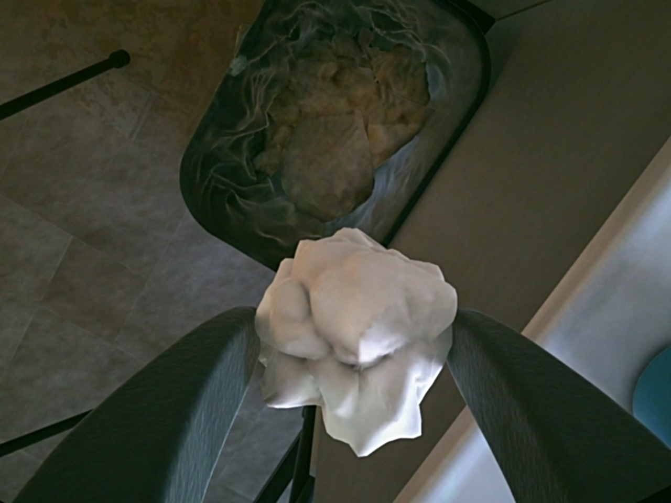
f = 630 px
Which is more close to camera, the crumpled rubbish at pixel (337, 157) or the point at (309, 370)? the point at (309, 370)
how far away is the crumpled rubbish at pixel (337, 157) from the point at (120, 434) roughly 30.6 in
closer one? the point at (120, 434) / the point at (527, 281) the point at (120, 434)
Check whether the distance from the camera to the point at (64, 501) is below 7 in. yes
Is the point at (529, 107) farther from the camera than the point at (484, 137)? no
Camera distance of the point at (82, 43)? roughly 40.1 in
